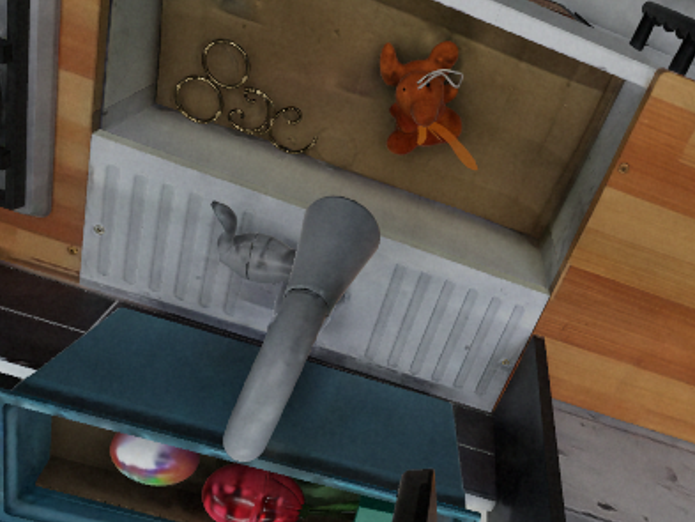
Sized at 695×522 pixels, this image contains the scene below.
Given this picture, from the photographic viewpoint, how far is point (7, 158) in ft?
1.527

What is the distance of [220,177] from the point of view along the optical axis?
47.9 cm

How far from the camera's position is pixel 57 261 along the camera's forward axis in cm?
52.6

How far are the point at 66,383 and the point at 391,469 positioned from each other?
182mm

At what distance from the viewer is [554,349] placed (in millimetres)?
485

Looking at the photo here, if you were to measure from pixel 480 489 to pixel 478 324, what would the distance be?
121mm

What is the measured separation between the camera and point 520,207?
547mm

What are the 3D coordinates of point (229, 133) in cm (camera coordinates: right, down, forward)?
(-8.6, -9.5, 56.5)

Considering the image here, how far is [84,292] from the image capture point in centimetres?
52.3

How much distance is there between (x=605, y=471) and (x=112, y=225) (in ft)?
1.276

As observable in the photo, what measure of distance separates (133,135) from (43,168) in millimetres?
61

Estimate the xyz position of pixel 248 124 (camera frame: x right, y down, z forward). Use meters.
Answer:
(-0.071, -0.102, 0.563)

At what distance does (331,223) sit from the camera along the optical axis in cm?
31.1

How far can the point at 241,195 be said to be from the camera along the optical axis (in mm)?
478
